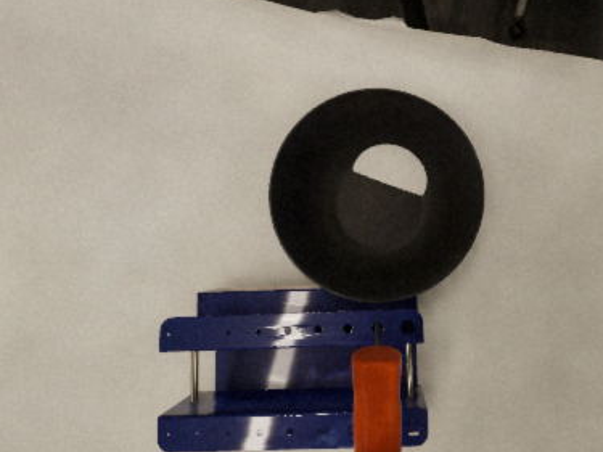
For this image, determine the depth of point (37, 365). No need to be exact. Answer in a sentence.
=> Point (37, 365) sits 15 inches from the camera.
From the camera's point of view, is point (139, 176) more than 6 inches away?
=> Yes.
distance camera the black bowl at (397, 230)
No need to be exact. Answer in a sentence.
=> The black bowl at (397, 230) is at a depth of 12 inches.
